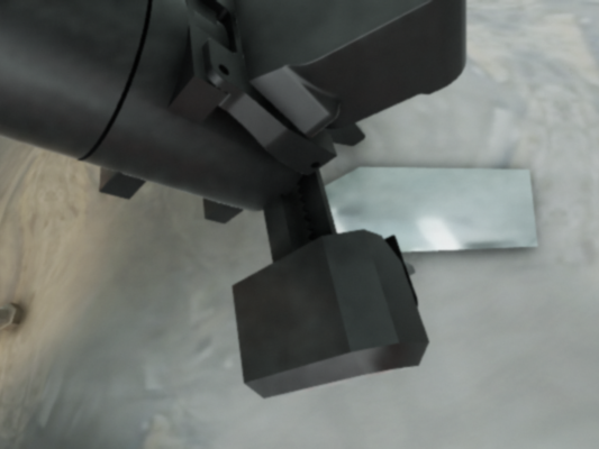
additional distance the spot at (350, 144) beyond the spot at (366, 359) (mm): 139
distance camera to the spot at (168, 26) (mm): 89
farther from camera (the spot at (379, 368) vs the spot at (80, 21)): spot at (379, 368)
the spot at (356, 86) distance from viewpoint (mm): 100
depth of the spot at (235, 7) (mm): 110
